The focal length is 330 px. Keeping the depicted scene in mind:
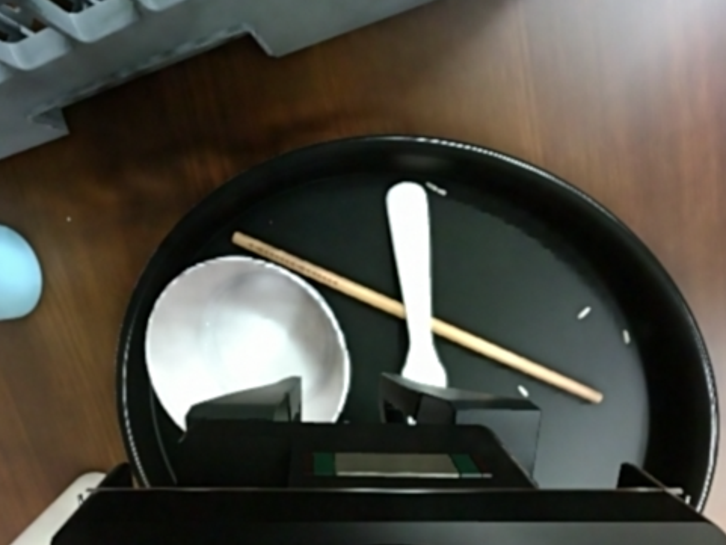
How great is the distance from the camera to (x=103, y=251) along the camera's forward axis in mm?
219

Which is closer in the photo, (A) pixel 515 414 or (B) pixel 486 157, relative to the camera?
(A) pixel 515 414

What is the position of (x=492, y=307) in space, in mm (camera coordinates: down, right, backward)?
(22, 73, -205)

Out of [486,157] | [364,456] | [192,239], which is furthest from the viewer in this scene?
[192,239]

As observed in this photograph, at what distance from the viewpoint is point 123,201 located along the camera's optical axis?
0.213m

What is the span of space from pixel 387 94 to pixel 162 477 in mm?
314

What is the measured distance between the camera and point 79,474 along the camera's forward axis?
0.801 feet

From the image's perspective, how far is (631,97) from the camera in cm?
19.5

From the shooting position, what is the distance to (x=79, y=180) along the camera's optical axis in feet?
0.700

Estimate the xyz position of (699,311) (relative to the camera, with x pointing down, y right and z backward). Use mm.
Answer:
(23, 177, -205)

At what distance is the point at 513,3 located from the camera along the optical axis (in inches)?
7.55

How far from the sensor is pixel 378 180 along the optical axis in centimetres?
20.0

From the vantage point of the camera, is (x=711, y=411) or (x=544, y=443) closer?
(x=711, y=411)

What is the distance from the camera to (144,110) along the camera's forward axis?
20.6cm

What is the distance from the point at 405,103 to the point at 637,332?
7.15 inches

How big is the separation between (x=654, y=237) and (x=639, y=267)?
0.034 m

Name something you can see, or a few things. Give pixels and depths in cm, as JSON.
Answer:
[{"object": "white fork", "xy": [405, 242], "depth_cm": 19.6}, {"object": "wooden chopstick", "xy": [347, 287], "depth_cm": 20.0}]

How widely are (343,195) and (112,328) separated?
0.205 metres
